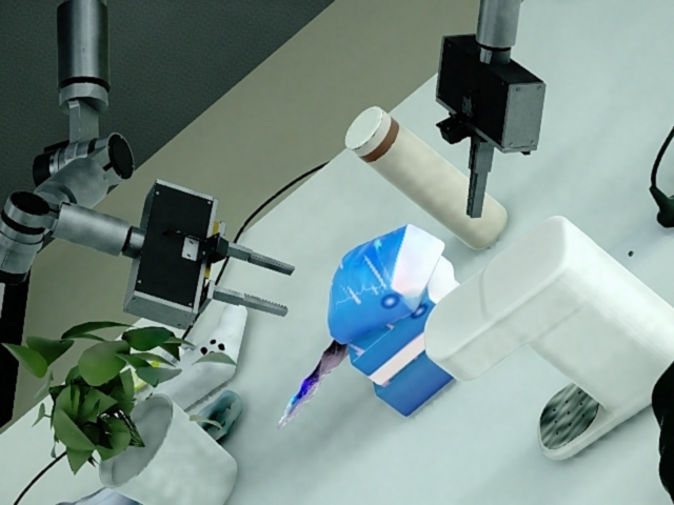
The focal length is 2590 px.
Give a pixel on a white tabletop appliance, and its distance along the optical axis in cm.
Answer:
(536, 304), 259.7 cm

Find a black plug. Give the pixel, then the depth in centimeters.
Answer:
(662, 203), 283.3 centimeters

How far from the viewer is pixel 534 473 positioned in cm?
277.8

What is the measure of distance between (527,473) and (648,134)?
0.454 metres

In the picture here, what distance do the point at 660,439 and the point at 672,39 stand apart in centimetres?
73.9

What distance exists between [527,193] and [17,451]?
995 millimetres

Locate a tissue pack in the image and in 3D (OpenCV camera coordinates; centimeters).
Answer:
[376,300], at (4.5, 5.4, 291.6)

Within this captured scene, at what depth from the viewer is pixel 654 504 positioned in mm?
2599

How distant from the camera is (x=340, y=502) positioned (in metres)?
3.027

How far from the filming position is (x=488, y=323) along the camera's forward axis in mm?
2618

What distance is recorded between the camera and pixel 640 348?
8.664ft

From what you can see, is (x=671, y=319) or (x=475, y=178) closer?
(x=671, y=319)

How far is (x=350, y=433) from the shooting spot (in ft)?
10.160

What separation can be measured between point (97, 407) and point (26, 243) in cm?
28.5

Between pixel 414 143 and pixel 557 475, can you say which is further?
pixel 414 143

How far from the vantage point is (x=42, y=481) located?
3620 mm

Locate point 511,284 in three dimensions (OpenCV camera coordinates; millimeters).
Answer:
(177, 33, 2624)

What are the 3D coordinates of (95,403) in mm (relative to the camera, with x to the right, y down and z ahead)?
(-293, 183, 3137)

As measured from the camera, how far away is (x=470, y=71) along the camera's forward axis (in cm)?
281.2

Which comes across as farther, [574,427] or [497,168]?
[497,168]

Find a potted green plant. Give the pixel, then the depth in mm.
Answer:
[146,456], 3196 mm

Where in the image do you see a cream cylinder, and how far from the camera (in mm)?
(361, 139), 3008 mm

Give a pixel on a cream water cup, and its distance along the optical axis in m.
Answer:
(400, 166), 3.023 m
